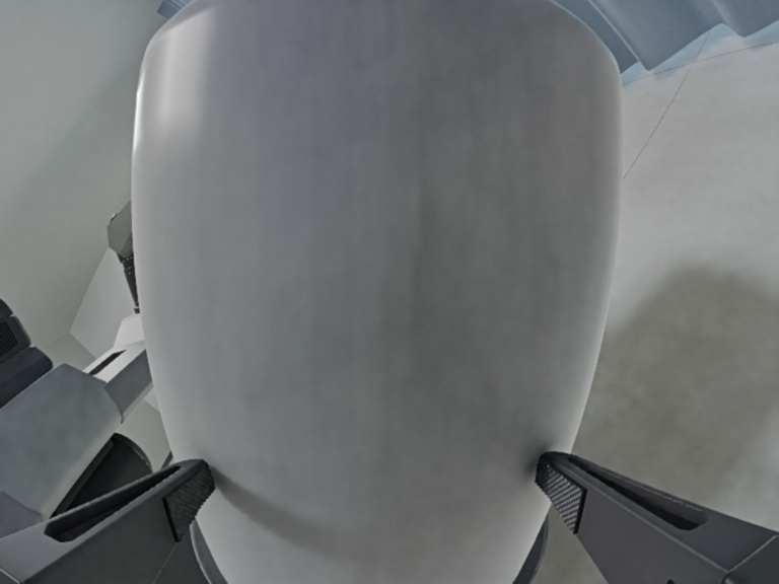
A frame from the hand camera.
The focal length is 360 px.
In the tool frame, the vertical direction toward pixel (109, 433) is down.
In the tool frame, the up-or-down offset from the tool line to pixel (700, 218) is 13 cm up.
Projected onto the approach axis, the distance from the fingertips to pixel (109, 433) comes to 20 cm.
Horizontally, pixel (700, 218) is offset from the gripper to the right.
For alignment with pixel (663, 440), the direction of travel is right.
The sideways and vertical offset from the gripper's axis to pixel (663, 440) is 20 cm to the right and 5 cm down.
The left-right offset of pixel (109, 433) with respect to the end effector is 28 cm to the left.
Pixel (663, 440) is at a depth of 19 cm.
